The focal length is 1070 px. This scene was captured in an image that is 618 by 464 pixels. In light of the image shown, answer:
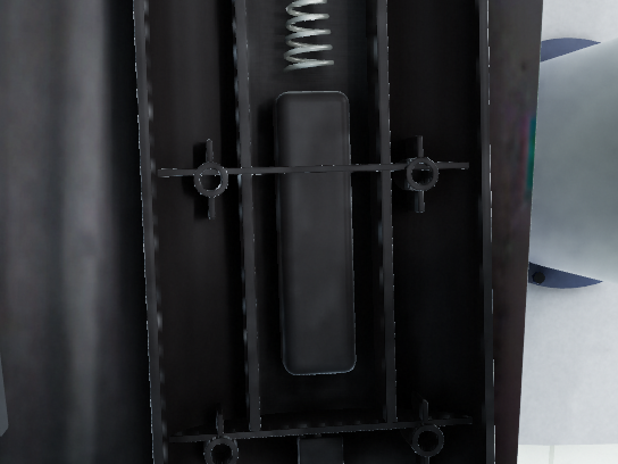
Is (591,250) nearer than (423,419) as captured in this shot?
No

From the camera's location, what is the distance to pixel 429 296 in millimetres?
146

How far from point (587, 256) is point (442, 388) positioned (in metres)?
0.57

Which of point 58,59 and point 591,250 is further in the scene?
point 591,250

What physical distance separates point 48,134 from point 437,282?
56mm

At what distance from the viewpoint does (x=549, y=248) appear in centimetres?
76.4

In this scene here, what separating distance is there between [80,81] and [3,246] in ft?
0.08

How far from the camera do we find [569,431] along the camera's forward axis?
3.050 feet

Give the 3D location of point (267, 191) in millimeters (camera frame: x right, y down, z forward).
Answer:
(-6, -5, 147)

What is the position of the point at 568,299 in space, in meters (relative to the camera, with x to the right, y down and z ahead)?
(0.227, 0.059, 0.923)

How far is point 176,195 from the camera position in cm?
13.9

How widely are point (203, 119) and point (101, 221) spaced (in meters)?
0.02

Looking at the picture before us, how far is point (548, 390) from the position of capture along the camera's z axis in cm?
92.5

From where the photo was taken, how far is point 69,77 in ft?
0.48

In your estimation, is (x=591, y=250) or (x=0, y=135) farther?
(x=591, y=250)

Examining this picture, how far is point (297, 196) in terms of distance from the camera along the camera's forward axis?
0.14 m

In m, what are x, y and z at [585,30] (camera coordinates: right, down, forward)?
(0.237, -0.173, 0.913)

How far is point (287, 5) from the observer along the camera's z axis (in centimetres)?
14.7

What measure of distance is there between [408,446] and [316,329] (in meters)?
0.02

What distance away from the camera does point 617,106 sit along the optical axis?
59.1 centimetres

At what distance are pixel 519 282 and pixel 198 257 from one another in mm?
47
